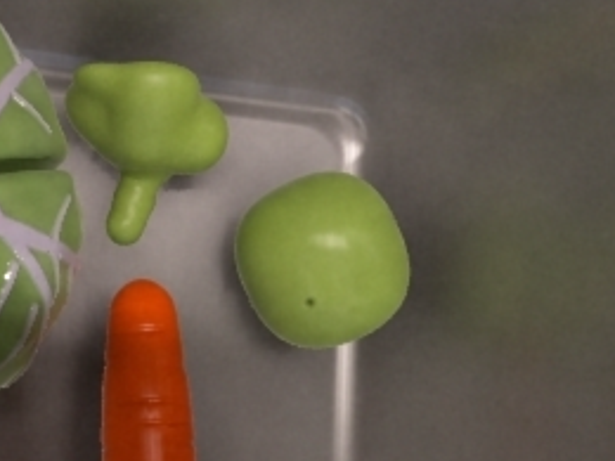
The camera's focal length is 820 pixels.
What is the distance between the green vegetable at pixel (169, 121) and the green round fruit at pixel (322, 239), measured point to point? 0.036 meters
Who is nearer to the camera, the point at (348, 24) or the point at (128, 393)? the point at (128, 393)
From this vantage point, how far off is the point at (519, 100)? 0.172 meters
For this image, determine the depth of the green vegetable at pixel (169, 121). 0.150 meters
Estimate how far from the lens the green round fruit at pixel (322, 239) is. 0.157 meters
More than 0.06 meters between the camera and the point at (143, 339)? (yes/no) yes
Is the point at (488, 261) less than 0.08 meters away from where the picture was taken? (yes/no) no
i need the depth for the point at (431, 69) 0.182 meters
